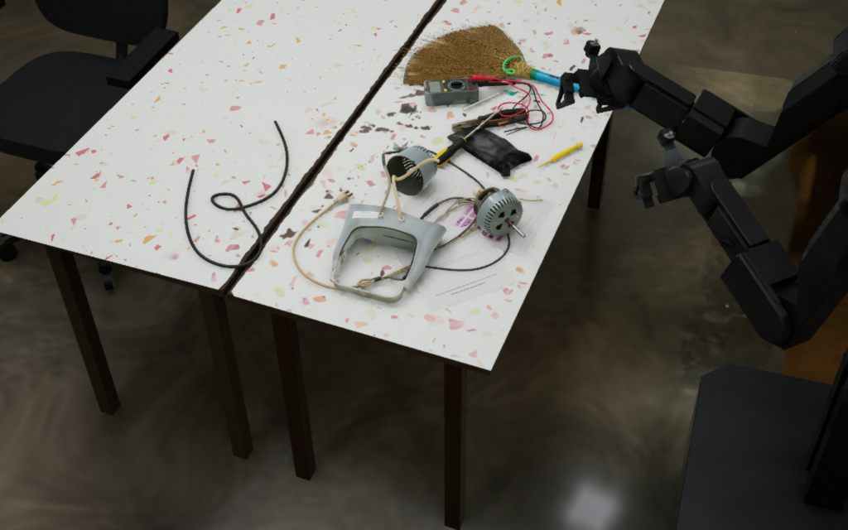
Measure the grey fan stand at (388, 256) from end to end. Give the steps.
Actual size ≈ 19.4 cm
Opposite edges: (337, 240), (423, 268)
Size in pixels = √((423 − 337)² + (268 − 240)²) = 90 px
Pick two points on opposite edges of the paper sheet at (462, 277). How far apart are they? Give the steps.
Actual size ≈ 19.5 cm
Opposite edges: (420, 292), (504, 263)
Size in pixels = √((504 − 420)² + (292 − 263)²) = 89 px
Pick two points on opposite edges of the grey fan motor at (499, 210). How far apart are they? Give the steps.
Actual size ≈ 10.2 cm
Opposite edges: (499, 188), (499, 236)
Size in pixels = 236 − 188 = 48 px
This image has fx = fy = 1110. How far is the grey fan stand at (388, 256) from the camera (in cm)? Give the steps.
Distance = focal length × actual size ÷ size in pixels = 1110 × 19.4 ÷ 90 = 239.3 cm
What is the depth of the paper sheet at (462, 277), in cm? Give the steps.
Distance = focal length × actual size ÷ size in pixels = 1110 × 19.5 ÷ 89 = 243.2 cm
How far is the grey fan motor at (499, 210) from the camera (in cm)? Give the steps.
Distance = focal length × actual size ÷ size in pixels = 1110 × 10.2 ÷ 48 = 235.9 cm
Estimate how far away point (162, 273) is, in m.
2.350
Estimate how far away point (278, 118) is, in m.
2.744
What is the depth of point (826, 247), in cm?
182.1
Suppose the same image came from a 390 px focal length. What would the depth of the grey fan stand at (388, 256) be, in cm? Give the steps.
Distance = focal length × actual size ÷ size in pixels = 390 × 19.4 ÷ 90 = 84.1 cm
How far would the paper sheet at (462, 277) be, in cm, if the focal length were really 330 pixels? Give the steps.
Distance = focal length × actual size ÷ size in pixels = 330 × 19.5 ÷ 89 = 72.3 cm
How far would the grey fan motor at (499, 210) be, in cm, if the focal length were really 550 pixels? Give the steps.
Distance = focal length × actual size ÷ size in pixels = 550 × 10.2 ÷ 48 = 116.9 cm
